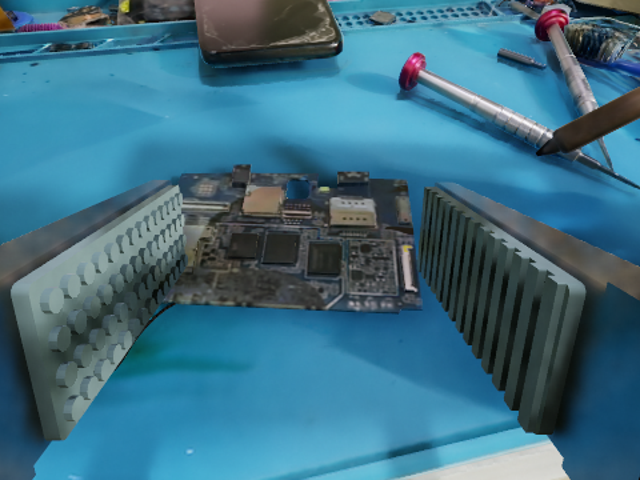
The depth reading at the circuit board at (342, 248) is 15.2 centimeters.
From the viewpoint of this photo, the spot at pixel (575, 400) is 5.1 centimeters away.
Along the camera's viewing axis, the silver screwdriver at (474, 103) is 19.7 centimeters out.
